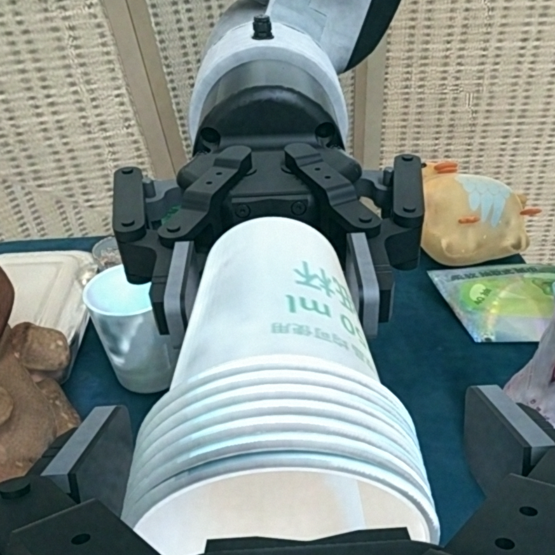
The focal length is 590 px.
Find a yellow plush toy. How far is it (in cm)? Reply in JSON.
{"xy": [472, 215], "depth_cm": 63.8}
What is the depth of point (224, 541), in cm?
8.9
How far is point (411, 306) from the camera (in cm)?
64.5
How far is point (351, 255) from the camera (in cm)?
20.5
